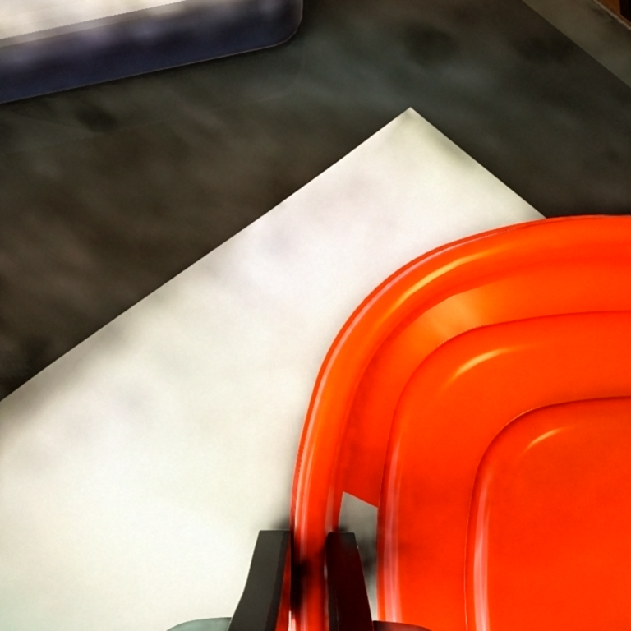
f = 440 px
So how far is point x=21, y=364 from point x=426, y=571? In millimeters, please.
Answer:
roughly 104 millimetres
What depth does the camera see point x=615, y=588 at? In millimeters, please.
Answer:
roughly 91 millimetres
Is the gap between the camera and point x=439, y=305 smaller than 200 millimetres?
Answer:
yes
